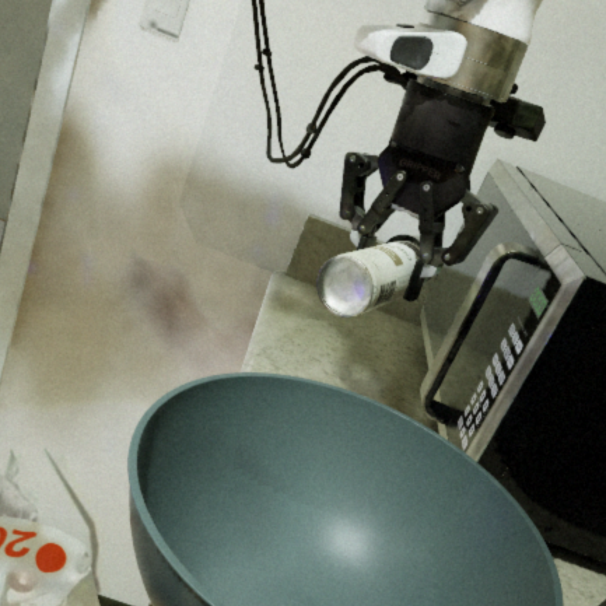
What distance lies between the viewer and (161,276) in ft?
4.05

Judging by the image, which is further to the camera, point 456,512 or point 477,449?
point 477,449

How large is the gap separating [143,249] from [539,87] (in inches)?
24.47

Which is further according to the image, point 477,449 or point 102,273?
point 102,273

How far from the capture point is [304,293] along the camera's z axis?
1163 millimetres

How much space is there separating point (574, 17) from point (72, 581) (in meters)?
1.16

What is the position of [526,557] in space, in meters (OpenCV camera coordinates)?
(0.158, 0.180, 0.546)

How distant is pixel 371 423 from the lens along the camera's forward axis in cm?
64.5

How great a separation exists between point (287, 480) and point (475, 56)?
362 mm

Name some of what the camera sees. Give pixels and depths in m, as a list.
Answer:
- bowl [357, 543]: 0.630 m

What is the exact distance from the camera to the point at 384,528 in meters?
0.63

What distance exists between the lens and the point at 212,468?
1.982 ft

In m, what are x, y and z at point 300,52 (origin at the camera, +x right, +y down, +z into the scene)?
(-0.004, -0.342, 1.096)

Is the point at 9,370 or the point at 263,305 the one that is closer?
the point at 263,305

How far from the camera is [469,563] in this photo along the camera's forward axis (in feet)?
1.92

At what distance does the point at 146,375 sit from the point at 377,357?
44.2cm

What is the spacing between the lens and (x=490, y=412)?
0.72 metres

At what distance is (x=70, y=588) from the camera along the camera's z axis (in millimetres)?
1301
